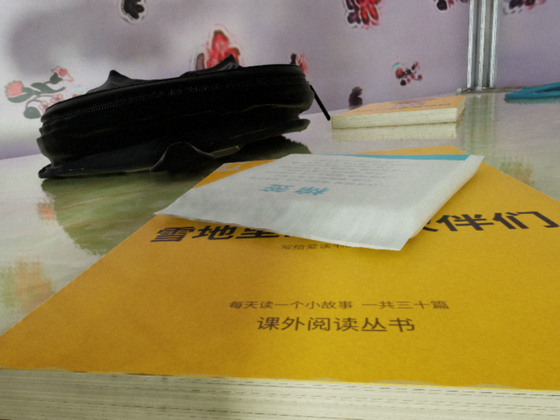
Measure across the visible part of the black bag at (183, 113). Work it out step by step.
Real size ≈ 24.5 cm
Endpoints: (40, 134), (317, 95)
Size in pixels = √((317 - 40)² + (134 - 95)²) = 280 px
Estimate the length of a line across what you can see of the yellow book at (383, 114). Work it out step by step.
Real size ≈ 15.9 cm
Endpoints: (331, 119), (463, 108)
Size in pixels = √((463 - 331)² + (119 - 108)²) = 132 px
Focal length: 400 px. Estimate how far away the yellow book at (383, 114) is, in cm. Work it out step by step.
Distance from the camera = focal length · real size / size in pixels = 400 · 15.9 / 132 = 48.2 cm
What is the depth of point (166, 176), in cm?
33.2
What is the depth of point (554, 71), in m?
0.788
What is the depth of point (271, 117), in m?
0.355
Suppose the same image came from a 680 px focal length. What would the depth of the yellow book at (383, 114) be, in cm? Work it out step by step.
Distance from the camera = focal length · real size / size in pixels = 680 · 15.9 / 132 = 81.9 cm
